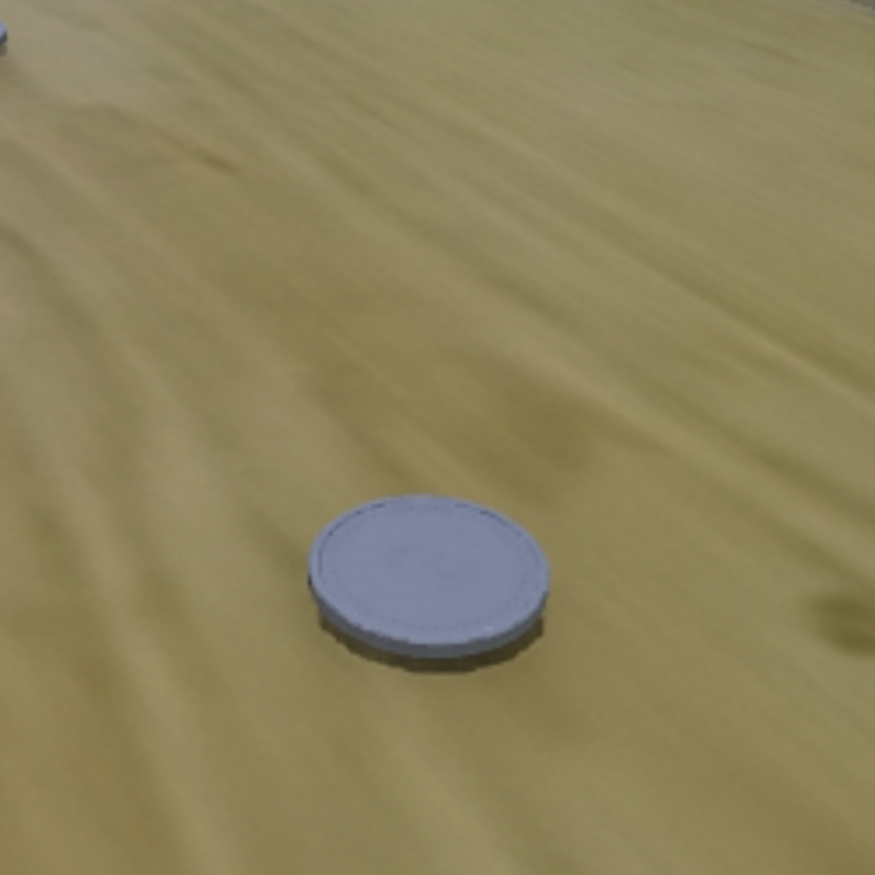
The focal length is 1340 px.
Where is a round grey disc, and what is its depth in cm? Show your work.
Location: (470, 586)
Edges: (308, 575), (549, 575)
Span in the image = 549 - 308 = 241 px
Actual span ≈ 1.9 cm
Depth = focal length · actual span / span in the image = 1340 · 1.9 / 241 = 10.6 cm
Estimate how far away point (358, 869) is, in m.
0.087
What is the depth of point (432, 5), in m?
0.244
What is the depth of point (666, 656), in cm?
10.5
